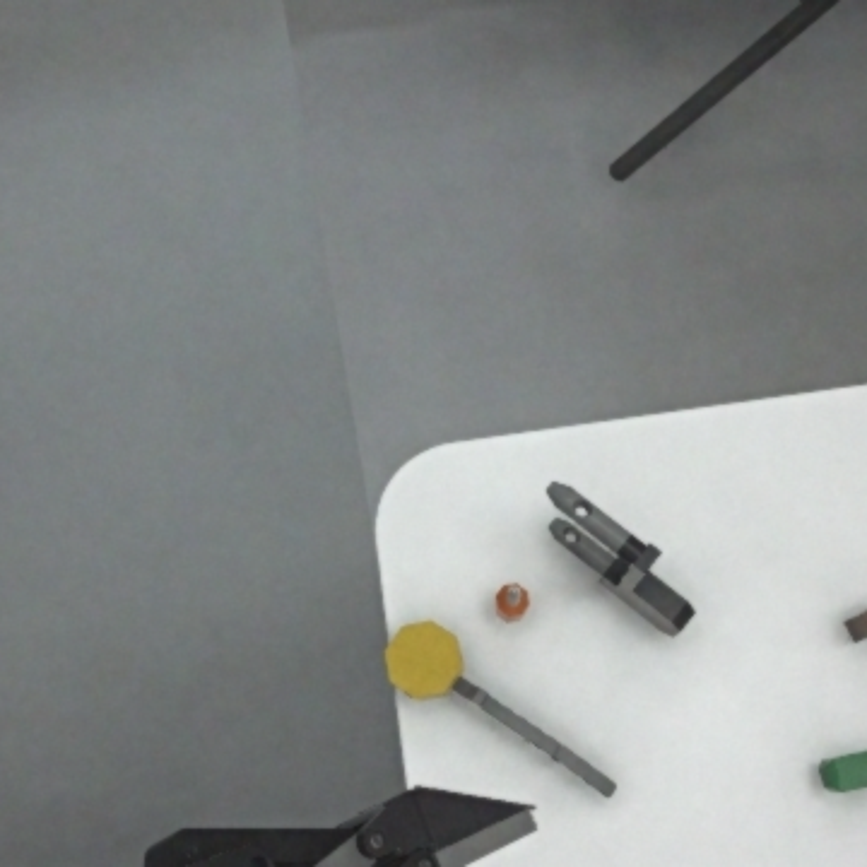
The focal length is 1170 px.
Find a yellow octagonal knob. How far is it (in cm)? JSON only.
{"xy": [425, 651], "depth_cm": 44.2}
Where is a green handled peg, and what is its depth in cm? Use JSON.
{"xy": [863, 769], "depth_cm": 42.2}
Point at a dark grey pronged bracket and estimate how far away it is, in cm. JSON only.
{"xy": [634, 591], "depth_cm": 43.3}
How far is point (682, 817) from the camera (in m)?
0.433
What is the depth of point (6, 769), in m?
1.243
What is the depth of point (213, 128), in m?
1.460
